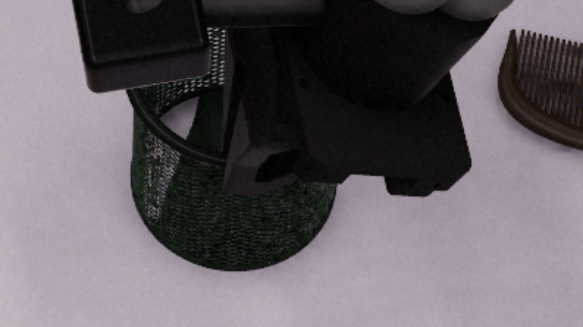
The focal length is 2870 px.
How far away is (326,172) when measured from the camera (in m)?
0.971

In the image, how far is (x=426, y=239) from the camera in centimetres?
115.9

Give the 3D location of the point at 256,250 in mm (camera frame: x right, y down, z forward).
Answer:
(-14, 35, 1151)

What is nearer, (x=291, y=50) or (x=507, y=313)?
(x=291, y=50)

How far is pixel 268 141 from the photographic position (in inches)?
39.22

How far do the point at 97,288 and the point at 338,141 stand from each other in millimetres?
199

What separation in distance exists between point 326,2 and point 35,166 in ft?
0.764

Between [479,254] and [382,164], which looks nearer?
[382,164]

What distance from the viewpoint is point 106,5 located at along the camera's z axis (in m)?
0.948

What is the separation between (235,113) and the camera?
103.9cm

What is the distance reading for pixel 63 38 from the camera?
3.903 feet

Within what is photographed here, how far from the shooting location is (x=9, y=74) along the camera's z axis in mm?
1180

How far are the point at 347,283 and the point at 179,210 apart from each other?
0.079 metres

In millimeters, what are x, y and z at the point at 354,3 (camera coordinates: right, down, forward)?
(21, -53, 956)

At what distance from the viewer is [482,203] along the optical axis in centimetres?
116.8

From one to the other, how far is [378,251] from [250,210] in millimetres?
75

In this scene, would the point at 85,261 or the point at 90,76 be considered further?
the point at 85,261
